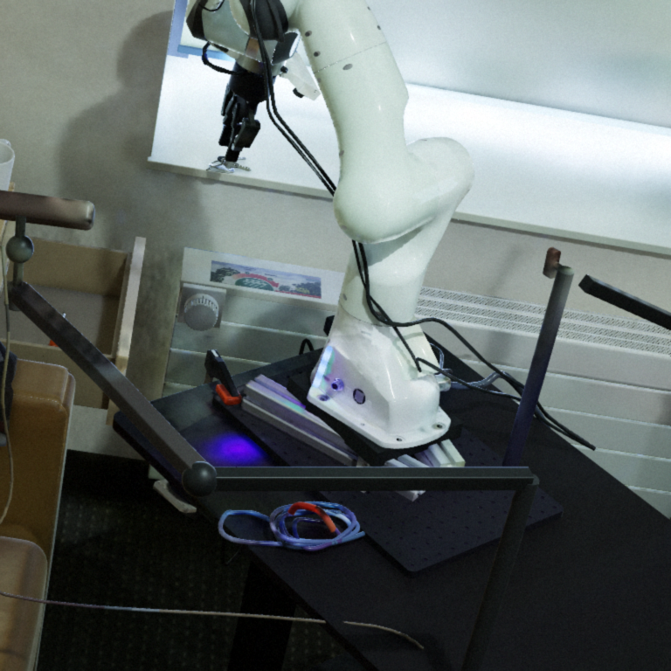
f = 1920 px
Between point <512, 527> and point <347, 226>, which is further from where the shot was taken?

point <347, 226>

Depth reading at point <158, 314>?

3.56 meters

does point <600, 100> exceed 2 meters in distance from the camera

yes

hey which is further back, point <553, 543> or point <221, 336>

point <221, 336>

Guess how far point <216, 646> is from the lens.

3.48 meters

